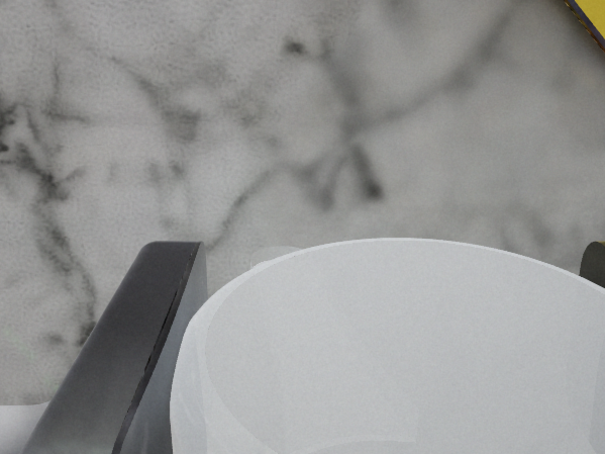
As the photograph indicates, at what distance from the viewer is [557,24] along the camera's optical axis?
15.5 cm

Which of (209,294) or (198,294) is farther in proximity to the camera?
(209,294)

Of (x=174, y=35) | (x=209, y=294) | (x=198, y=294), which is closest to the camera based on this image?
(x=198, y=294)

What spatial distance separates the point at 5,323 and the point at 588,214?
15.6cm

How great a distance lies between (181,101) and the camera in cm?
15.9

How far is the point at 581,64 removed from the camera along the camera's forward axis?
0.158m

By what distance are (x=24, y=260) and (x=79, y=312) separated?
20 mm

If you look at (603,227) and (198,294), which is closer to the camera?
(198,294)

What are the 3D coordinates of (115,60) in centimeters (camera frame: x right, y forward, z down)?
(-4.4, 15.5, -3.9)

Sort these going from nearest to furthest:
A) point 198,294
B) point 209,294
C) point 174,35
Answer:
point 198,294, point 174,35, point 209,294

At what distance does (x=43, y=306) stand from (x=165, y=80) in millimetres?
69

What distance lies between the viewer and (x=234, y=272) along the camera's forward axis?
17.4 cm

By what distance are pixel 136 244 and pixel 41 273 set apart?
0.087 ft

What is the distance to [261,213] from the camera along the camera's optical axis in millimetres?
169

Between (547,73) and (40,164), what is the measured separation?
0.410 ft

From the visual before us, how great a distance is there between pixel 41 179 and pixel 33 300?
34 millimetres

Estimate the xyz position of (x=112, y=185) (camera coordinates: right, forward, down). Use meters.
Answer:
(-0.047, 0.165, -0.010)

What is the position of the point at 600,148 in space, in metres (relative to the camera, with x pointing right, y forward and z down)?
(0.074, 0.165, -0.020)

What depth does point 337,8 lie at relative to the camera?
0.153 meters

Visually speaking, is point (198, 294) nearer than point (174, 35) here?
Yes

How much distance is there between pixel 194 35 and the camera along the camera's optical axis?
0.154 meters

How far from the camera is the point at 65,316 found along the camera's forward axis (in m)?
0.177

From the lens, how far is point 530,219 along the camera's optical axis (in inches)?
6.72
